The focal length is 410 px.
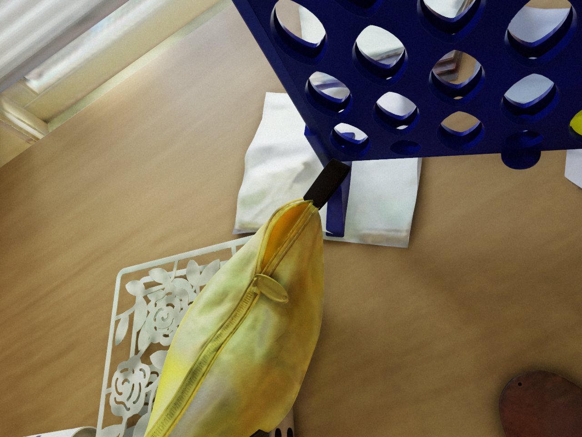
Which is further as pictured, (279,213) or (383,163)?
(383,163)

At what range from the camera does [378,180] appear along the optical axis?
342mm

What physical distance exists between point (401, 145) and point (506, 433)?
18.7 centimetres

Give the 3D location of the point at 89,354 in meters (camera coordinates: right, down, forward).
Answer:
(-0.196, 0.132, 0.399)

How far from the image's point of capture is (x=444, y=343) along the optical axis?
0.919ft

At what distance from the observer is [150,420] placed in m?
0.253

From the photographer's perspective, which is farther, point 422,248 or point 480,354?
point 422,248

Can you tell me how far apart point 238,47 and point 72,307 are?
348 millimetres

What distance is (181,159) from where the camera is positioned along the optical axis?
457mm

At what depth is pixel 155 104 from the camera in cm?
51.4

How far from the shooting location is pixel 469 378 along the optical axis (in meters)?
0.266

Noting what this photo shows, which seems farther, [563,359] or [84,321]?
[84,321]

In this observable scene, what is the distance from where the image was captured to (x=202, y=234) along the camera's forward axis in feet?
1.320

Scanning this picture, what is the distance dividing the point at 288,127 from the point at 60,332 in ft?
1.035

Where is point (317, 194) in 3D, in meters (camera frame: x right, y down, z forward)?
(0.018, -0.016, 0.280)

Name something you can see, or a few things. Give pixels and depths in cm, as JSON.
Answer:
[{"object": "yellow banana pouch", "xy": [259, 348], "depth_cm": 26.1}]

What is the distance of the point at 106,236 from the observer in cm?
45.6

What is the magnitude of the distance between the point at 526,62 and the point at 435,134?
0.069m
